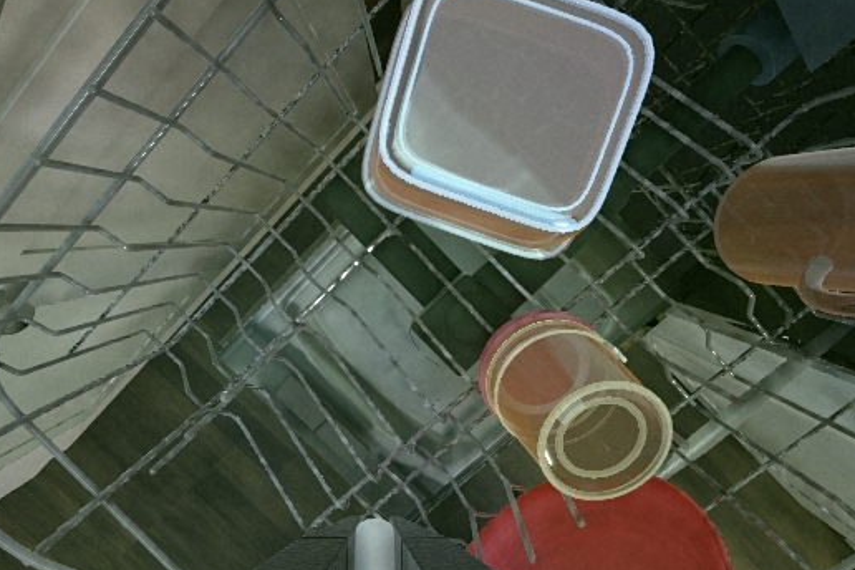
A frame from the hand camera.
From the hand's current position, the jar at (577, 415) is to the right.
The lateral and vertical move bringing the gripper in line with the food container at (489, 108) is 1.9 inches to the right and 6.5 inches up.
Looking down the gripper's axis, the fingertips are behind the jar at (577, 415) by 3.0 inches.
In the pointing direction, the distance still to close between the jaws and the food container at (489, 108) is 2.0 inches.
To be aimed dead at the jar at (577, 415), I should move in my camera view up.
